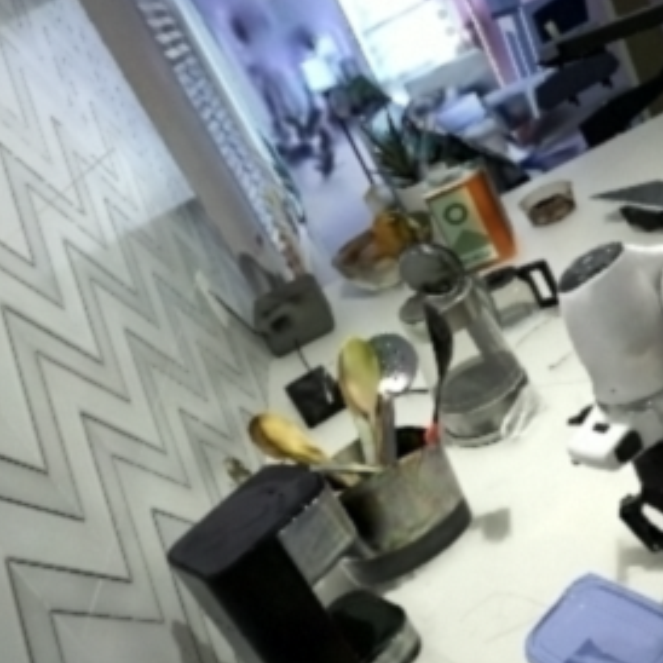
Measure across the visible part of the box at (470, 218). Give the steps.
True size ≈ 24.1 cm
Endpoints: (449, 169), (491, 265)
Size in pixels = √((491 - 449)² + (265 - 169)²) = 105 px
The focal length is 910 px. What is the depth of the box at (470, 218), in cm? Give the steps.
Depth = focal length × true size / size in pixels = 910 × 24.1 / 105 = 208.9 cm
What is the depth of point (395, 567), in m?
1.19
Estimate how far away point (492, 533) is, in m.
1.20
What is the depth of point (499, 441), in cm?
139.1
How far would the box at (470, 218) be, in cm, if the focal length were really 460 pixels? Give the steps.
Depth = focal length × true size / size in pixels = 460 × 24.1 / 105 = 105.6 cm
